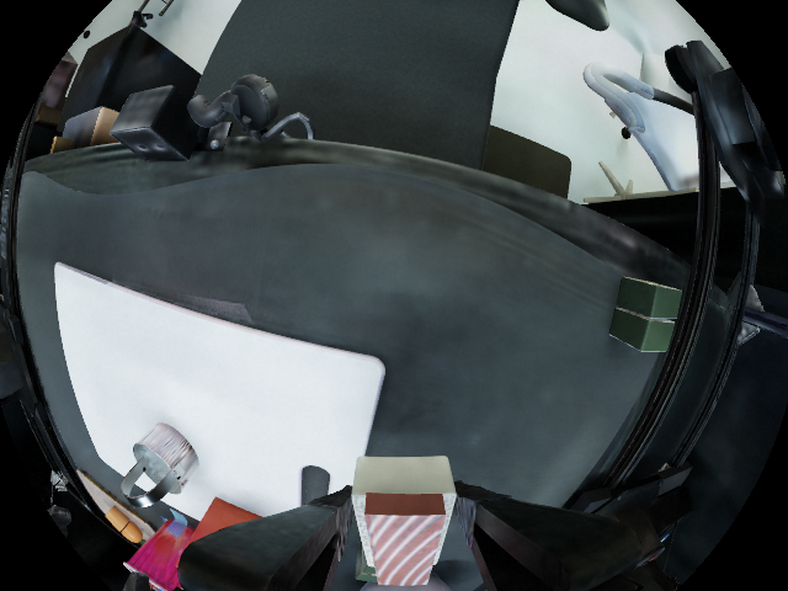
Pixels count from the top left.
How much should the end effector move right or left, up or down, and forward or back to get to the dark green block seen at (655, 336) (m)?
Right by 0.165 m, then up by 0.056 m, then forward by 0.025 m

How much should the end effector move right or left, up or down, and forward or back to get to the metal round cutter (m)?
Left by 0.173 m, then down by 0.053 m, then forward by 0.041 m

